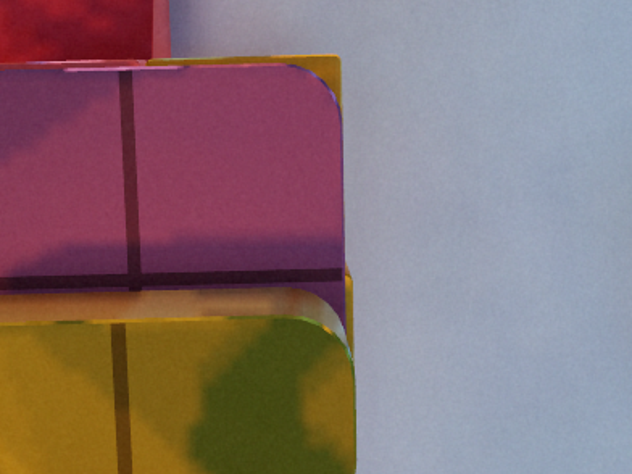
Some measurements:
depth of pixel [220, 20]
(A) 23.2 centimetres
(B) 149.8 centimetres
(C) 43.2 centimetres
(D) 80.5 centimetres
A
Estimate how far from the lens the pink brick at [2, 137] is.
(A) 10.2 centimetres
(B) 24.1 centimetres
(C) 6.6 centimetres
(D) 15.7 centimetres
D
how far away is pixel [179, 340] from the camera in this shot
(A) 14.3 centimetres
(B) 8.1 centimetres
A
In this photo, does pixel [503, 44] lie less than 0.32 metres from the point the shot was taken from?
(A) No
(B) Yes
B
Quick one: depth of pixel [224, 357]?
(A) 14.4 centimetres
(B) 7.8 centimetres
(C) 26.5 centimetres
A
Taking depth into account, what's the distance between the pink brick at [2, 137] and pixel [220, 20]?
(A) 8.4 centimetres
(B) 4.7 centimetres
A
